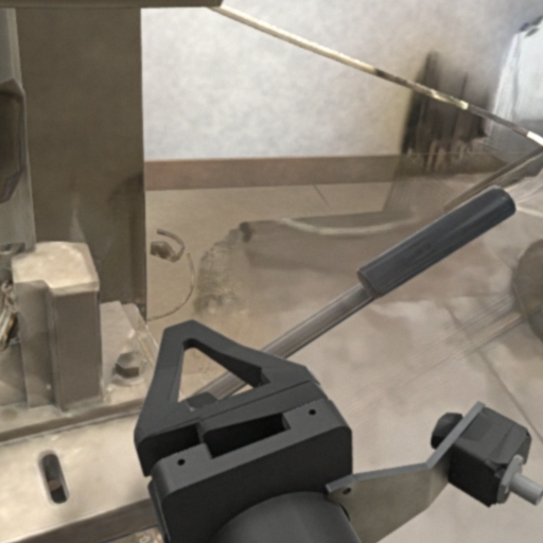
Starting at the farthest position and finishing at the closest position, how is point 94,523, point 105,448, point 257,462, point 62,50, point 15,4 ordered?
point 62,50, point 105,448, point 94,523, point 257,462, point 15,4

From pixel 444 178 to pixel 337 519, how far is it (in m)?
1.655

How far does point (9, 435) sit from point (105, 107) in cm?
25.3

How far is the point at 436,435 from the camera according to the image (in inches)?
11.24

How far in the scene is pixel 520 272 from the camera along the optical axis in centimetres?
144.3

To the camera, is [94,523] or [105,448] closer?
[94,523]

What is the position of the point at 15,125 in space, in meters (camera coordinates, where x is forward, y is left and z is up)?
(0.310, 0.109, 0.062)

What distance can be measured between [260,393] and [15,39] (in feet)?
0.873

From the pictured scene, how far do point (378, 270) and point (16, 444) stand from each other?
21.5cm

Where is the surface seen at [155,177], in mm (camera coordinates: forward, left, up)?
(1607, 257, 208)

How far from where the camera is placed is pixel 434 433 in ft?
0.939

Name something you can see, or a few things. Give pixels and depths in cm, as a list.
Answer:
- dark-handled lever [490,210]: 42.4 cm
- thin wire [483,112]: 81.4 cm

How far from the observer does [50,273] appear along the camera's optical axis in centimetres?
35.4

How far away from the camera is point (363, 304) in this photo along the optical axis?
432 millimetres

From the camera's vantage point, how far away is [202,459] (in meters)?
0.228

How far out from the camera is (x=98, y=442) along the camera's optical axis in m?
0.387

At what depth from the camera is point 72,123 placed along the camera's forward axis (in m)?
0.525

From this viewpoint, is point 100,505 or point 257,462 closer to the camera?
point 257,462
